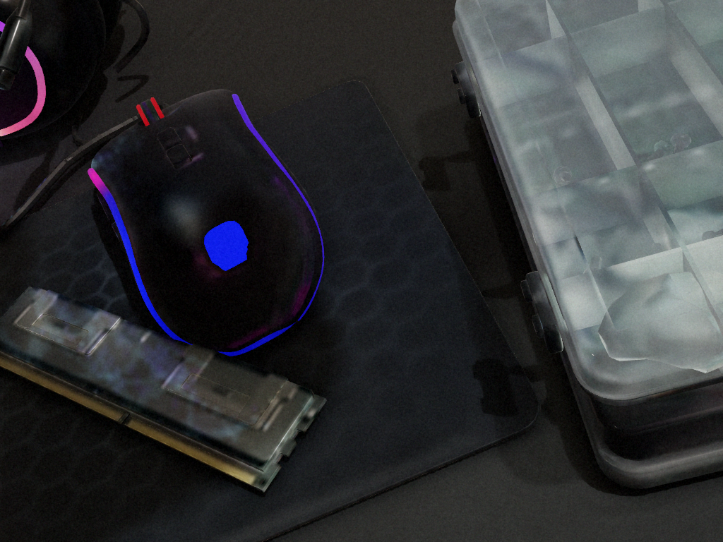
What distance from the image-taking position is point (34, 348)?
28.2 centimetres

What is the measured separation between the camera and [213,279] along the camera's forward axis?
10.02 inches

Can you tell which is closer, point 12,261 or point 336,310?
point 336,310

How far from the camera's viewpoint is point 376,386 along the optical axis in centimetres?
23.8

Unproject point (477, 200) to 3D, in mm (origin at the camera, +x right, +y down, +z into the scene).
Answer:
(37, -23, 281)

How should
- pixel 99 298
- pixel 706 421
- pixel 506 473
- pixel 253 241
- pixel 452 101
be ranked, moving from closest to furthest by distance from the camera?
pixel 706 421 → pixel 506 473 → pixel 253 241 → pixel 99 298 → pixel 452 101

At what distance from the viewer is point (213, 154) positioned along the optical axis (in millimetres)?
274

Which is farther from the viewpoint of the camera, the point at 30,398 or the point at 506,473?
the point at 30,398

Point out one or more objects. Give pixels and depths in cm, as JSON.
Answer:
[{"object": "black mouse", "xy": [227, 289], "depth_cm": 25.3}, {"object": "grey ram stick", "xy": [251, 413], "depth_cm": 23.7}, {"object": "thin dark cable", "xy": [15, 219], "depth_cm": 34.1}]

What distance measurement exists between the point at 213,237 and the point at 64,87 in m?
0.146

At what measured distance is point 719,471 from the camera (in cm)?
19.7

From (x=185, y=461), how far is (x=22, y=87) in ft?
0.629

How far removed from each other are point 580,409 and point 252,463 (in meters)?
0.084

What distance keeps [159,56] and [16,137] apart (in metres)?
0.076

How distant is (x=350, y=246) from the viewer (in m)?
0.280

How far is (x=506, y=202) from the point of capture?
27.6 cm

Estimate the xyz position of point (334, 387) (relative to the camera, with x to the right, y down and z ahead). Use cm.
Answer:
(-0.8, 3.3, 24.2)

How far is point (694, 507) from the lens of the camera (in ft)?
0.633
